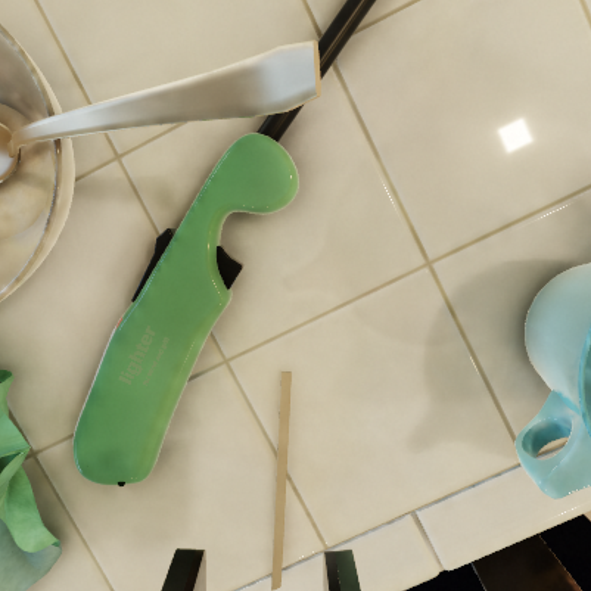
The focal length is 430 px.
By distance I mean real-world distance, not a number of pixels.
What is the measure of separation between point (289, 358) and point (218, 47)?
0.153 metres

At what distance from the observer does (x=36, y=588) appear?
240 millimetres

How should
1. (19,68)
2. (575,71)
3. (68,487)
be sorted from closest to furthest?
1. (19,68)
2. (575,71)
3. (68,487)

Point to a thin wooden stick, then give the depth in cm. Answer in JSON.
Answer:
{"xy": [277, 535], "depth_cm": 23.3}

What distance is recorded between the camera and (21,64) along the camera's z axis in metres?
0.156

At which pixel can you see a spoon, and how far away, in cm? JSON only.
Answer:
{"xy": [294, 83], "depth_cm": 9.9}

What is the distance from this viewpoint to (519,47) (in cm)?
19.4

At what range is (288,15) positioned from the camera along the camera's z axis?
0.191m

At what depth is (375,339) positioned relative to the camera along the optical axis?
217 mm

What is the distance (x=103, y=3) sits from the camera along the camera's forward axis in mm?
189

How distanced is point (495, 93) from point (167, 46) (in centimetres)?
15.5

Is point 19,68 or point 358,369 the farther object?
point 358,369

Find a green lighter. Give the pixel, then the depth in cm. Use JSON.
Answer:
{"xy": [180, 264], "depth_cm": 18.9}

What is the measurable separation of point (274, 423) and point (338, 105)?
0.159 meters

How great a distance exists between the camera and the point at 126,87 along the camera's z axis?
19.6cm

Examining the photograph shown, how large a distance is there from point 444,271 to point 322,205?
6.8 centimetres

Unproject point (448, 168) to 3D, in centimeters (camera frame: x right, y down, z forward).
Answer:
(7.3, -6.1, 20.3)

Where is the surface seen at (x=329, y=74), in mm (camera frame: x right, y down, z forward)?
(16, -104, 195)

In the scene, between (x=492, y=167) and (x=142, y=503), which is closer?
(x=492, y=167)

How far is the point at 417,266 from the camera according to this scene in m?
0.212
